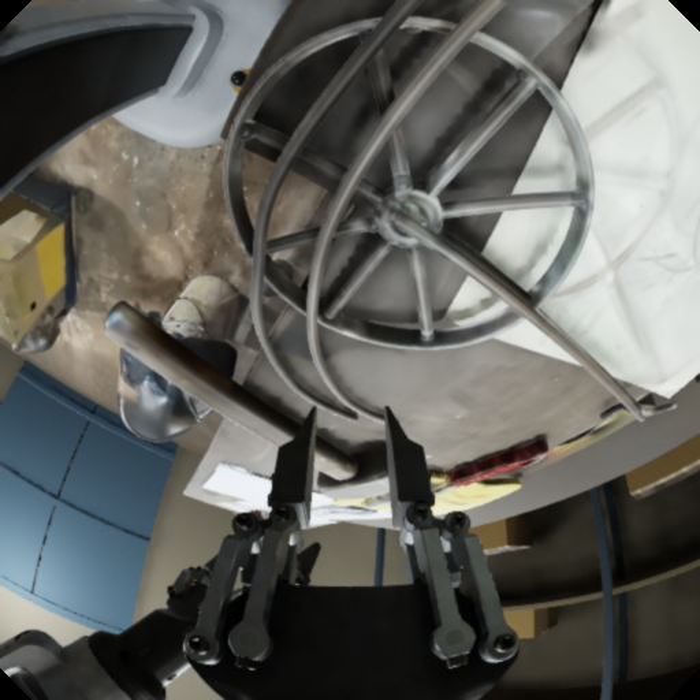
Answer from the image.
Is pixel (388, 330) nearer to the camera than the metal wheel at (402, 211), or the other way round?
metal wheel at (402, 211)
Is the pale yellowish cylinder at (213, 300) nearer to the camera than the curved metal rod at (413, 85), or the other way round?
curved metal rod
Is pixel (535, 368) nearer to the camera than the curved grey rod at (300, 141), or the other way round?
curved grey rod at (300, 141)
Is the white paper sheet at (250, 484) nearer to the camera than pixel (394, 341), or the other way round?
pixel (394, 341)
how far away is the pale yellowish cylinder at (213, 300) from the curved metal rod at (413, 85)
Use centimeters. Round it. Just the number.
130
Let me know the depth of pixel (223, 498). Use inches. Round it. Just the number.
24
